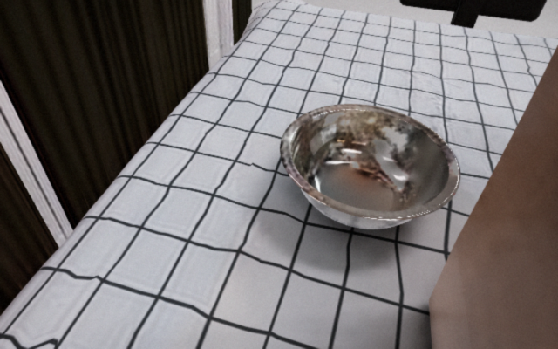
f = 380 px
Of the pair the spot at pixel (323, 152) and the spot at pixel (512, 138), the one farther out is the spot at pixel (323, 152).
From the viewpoint of this photo, the spot at pixel (446, 128) is 40.3 cm away.
Out of the spot at pixel (289, 152) and the silver metal bowl located at (403, 158), the one further from the camera is the silver metal bowl located at (403, 158).
The distance from the camera to the spot at pixel (462, 97) comes out to 45.2 cm.
Of the two, the spot at pixel (144, 303) and the spot at pixel (467, 92), the one nearest the camera is the spot at pixel (144, 303).
The spot at pixel (467, 92) lies at a distance from the silver metal bowl located at (403, 158) of about 19.4 cm.
